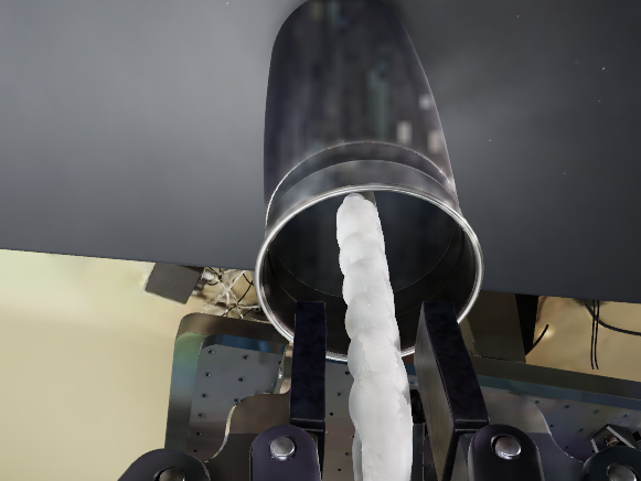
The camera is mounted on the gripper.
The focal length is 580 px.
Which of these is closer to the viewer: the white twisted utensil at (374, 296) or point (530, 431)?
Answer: Between the white twisted utensil at (374, 296) and point (530, 431), the one that comes first in depth is point (530, 431).
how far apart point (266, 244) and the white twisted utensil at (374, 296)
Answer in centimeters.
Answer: From point (266, 244) to the white twisted utensil at (374, 296) it is 7 cm.
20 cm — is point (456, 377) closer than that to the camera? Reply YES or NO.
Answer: YES
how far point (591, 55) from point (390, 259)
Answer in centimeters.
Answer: The 3D distance between point (591, 55) and point (390, 259) comes to 23 cm.
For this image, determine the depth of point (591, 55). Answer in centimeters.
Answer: From the lens, point (591, 55) is about 40 cm away.
